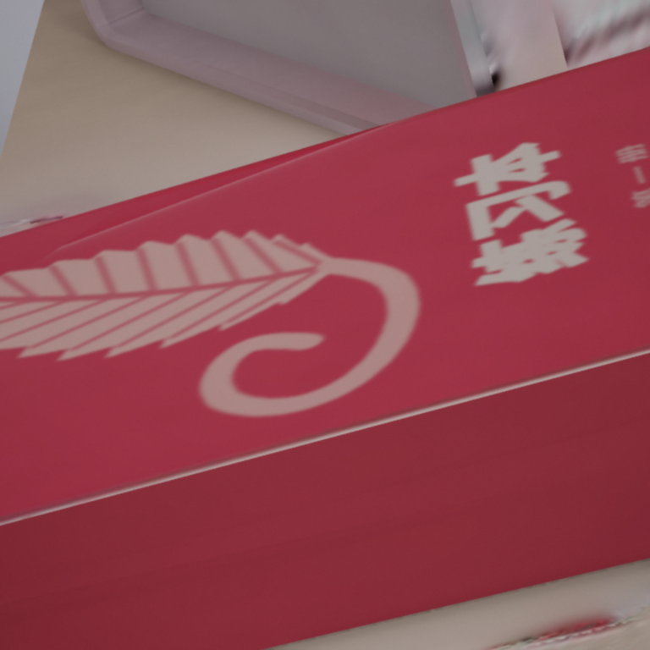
Input: Estimate, in the real 3D scene, the distance from the point at x=592, y=485 to the point at x=30, y=302. Measure in cm.
Output: 20.7
Input: please estimate depth for the point at x=592, y=485
Measure in cm.
Output: 58.7
Input: Compute the norm of the vector from the point at x=283, y=178 to the point at x=189, y=405. Measure in cm.
Output: 14.7
Input: What's the depth to the point at x=327, y=230, in cm?
Output: 69.8
Input: Please determine whether the point at x=263, y=559 is closer to the camera than the point at x=30, y=302.
Output: yes
Input: The point at x=189, y=405 is it farther from camera than the point at x=167, y=260?
Output: no
Input: please estimate depth for the point at x=283, y=178
Measure in cm.
Output: 74.8
Input: How far is the point at x=263, y=559 away from the point at x=167, y=260, in cm?
Output: 14.5
